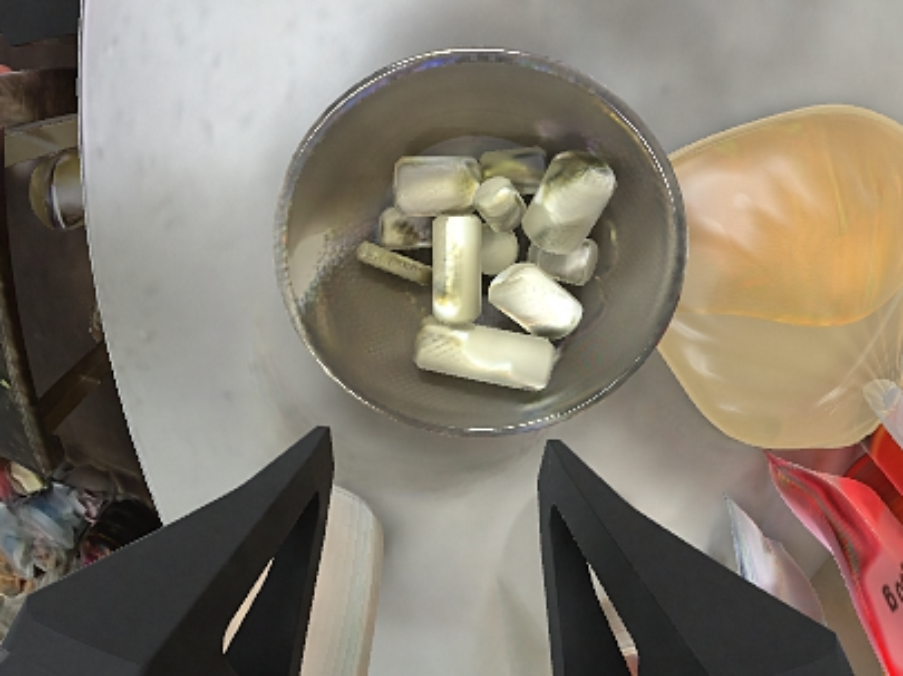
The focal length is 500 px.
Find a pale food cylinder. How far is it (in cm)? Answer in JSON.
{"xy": [476, 360], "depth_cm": 19.0}
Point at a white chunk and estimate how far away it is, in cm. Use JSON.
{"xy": [447, 282], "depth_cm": 18.8}
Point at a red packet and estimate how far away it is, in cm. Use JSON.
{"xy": [868, 558], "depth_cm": 15.7}
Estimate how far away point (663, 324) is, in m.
0.18
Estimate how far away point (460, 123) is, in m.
0.19
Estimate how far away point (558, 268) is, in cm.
19.8
